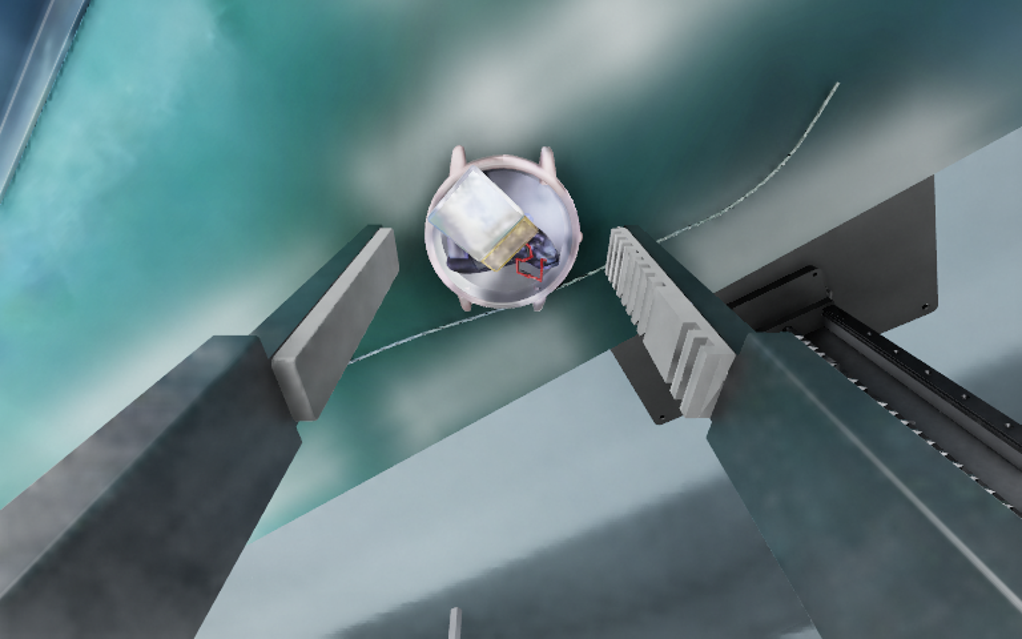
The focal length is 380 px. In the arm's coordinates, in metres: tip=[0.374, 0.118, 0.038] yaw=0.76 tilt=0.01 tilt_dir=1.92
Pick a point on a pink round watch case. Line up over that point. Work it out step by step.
Pink round watch case: pixel (547, 200)
Where the gripper would land: (503, 241)
Offset right in the picture ≈ 0.012 m
Offset up in the picture ≈ 0.010 m
Picture right, in the arm's axes = (cos(yaw), sin(yaw)) = (cos(0.76), sin(0.76)) = (0.725, 0.689)
Picture up, in the arm's axes = (-sin(yaw), cos(yaw)) = (-0.689, 0.725)
Move = offset right × picture right + offset up × picture up = 0.012 × (0.725, 0.689) + 0.010 × (-0.689, 0.725) = (0.002, 0.016) m
Goal = tip + move = (0.374, 0.118) + (0.002, 0.016) = (0.376, 0.134) m
Distance to move = √(0.002² + 0.016²) = 0.016 m
Lined up to begin with (within 0.02 m)? 0.016 < 0.02, so yes
